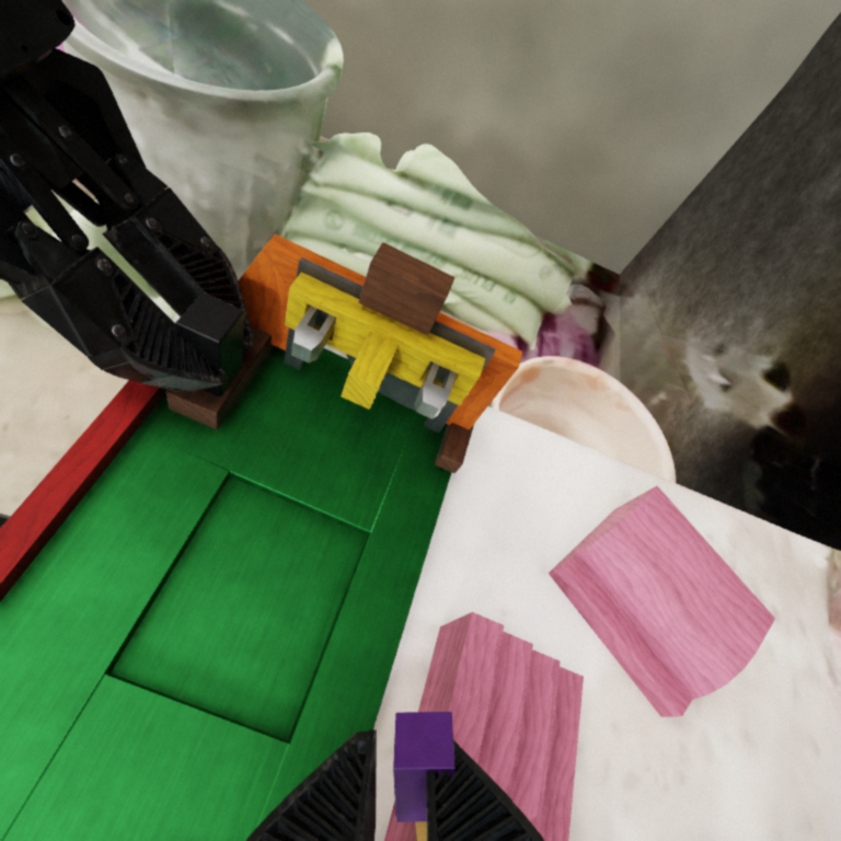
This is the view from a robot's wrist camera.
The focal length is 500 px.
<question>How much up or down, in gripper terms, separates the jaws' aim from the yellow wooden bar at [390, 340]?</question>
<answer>up 11.1 centimeters</answer>
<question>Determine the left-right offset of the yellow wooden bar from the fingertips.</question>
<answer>left 1.4 centimeters</answer>
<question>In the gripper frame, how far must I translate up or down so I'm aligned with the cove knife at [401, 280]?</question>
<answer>up 13.5 centimeters</answer>
